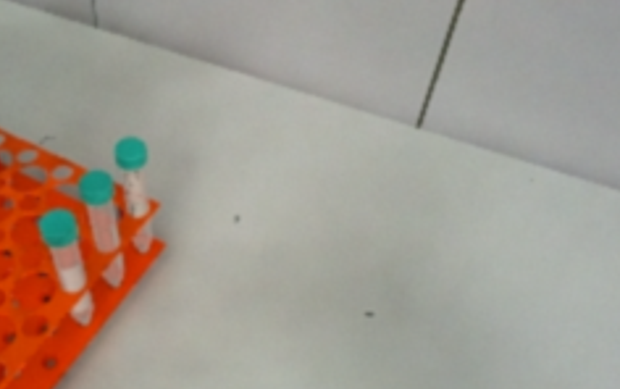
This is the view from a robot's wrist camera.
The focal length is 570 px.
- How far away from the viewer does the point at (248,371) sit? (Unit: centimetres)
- 39.9 centimetres
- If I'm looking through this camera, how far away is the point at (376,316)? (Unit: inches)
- 17.5 inches
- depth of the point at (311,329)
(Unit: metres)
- 0.428 metres
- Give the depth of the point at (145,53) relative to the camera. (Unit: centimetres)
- 62.9 centimetres
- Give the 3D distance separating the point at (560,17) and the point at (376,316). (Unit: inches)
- 10.9 inches
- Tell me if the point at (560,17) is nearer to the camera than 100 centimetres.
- yes
